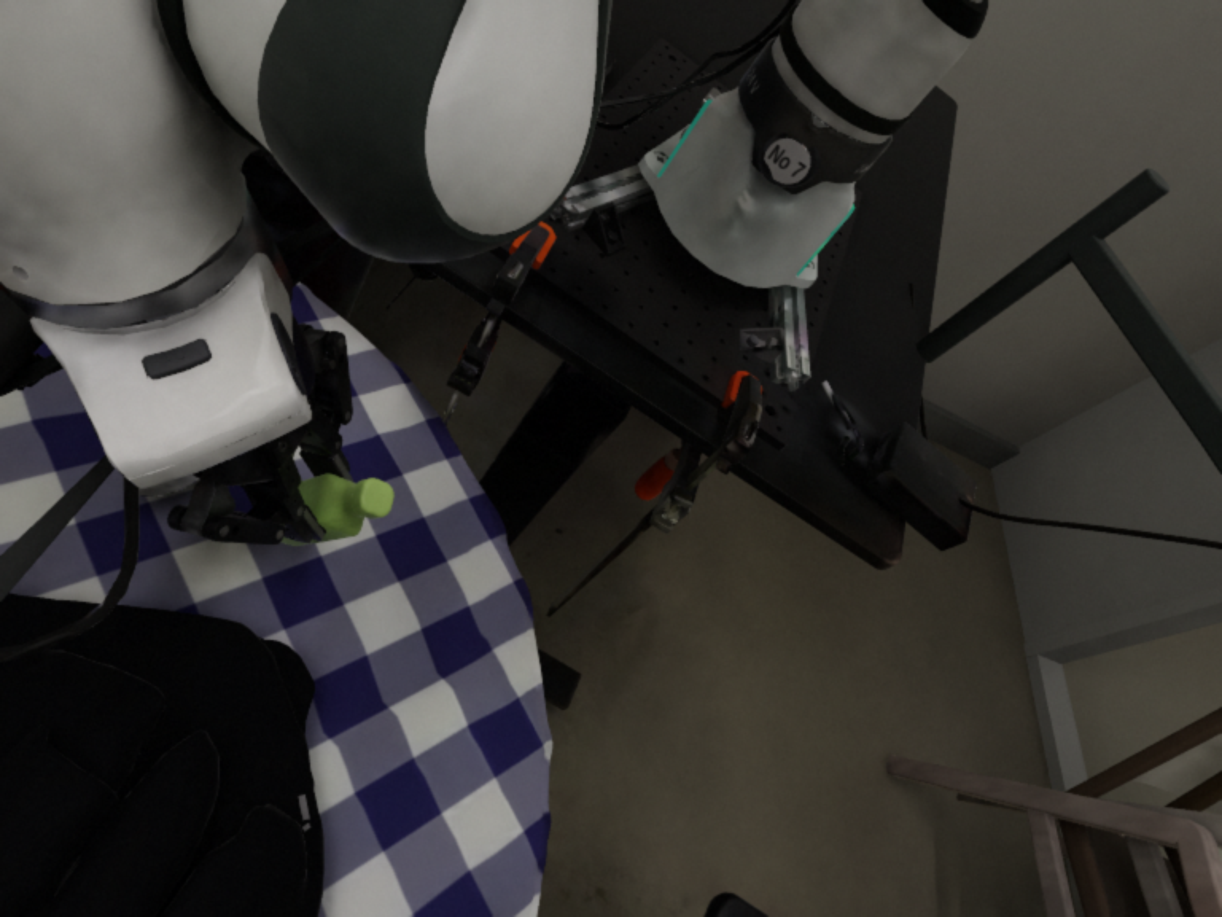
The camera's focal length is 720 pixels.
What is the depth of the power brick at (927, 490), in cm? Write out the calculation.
True size ≈ 10.3 cm
Endpoints: (877, 447), (970, 526)
Size in the image = sqrt((970 - 877)^2 + (526 - 447)^2) = 122 px
Distance = focal length * true size / size in the image = 720 * 10.3 / 122 = 60.8 cm
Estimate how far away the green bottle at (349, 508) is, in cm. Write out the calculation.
True size ≈ 3.7 cm
Endpoints: (343, 477), (355, 536)
Size in the image = sqrt((355 - 343)^2 + (536 - 477)^2) = 60 px
Distance = focal length * true size / size in the image = 720 * 3.7 / 60 = 44.4 cm
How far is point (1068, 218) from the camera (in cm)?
165.7
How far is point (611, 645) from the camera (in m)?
1.453
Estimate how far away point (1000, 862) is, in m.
1.647
